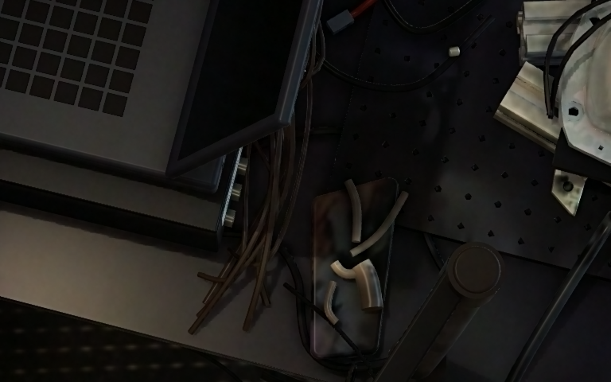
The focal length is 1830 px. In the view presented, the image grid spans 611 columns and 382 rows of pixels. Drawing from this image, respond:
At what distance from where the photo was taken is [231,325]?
1494mm

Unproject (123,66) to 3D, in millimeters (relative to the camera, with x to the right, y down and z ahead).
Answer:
(-139, -95, 1398)

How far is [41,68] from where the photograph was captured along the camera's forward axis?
54.96 inches

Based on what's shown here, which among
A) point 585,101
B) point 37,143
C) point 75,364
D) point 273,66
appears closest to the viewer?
point 273,66

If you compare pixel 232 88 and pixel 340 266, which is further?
pixel 340 266

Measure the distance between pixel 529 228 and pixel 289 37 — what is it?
1.338ft

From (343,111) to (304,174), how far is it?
2.49 inches

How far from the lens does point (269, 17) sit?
123.2 cm

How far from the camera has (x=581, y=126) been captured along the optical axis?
1.470 m

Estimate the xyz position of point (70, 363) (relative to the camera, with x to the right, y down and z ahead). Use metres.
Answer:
(-0.277, 0.203, 2.163)

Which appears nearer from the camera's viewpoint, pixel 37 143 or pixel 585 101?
pixel 37 143

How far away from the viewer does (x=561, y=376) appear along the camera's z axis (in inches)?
58.83

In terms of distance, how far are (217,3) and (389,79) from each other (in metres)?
0.205

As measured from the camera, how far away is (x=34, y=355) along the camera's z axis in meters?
2.164

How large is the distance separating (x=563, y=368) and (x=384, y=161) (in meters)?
0.223

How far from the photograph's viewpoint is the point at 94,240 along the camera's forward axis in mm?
1504

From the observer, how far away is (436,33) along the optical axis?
1539mm

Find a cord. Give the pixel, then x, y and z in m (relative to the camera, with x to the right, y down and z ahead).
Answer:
[299,316], at (-0.005, 0.102, 1.490)
